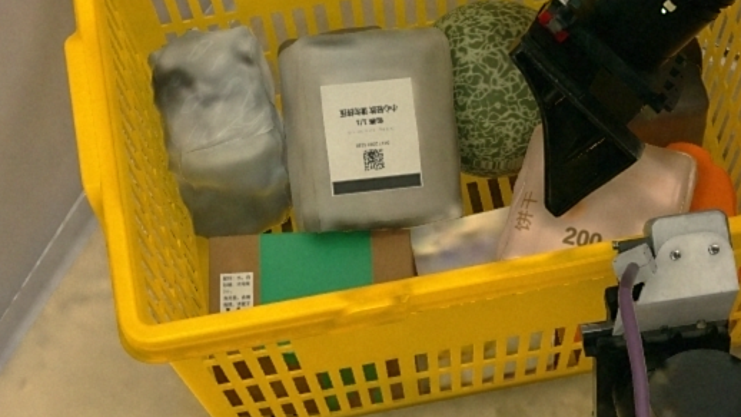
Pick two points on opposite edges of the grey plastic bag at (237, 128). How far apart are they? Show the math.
Actual size ≈ 8.3 cm
Opposite edges: (164, 145), (281, 119)
Size in the image = √((281 − 164)² + (145 − 119)²) = 120 px
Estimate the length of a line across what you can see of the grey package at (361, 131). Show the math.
Actual size ≈ 11.2 cm
Opposite edges: (286, 138), (456, 123)
Size in the image = √((456 − 286)² + (138 − 123)²) = 171 px
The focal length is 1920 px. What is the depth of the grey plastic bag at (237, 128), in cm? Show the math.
Distance from the camera = focal length × actual size / size in the image = 1920 × 8.3 / 120 = 132.8 cm
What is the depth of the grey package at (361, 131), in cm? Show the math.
Distance from the camera = focal length × actual size / size in the image = 1920 × 11.2 / 171 = 125.8 cm
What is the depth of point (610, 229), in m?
1.211
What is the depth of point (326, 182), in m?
1.220
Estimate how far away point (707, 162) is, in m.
1.259
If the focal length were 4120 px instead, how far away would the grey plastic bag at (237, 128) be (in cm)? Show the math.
Distance from the camera = focal length × actual size / size in the image = 4120 × 8.3 / 120 = 285.0 cm
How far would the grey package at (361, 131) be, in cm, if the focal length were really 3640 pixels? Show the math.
Distance from the camera = focal length × actual size / size in the image = 3640 × 11.2 / 171 = 238.4 cm
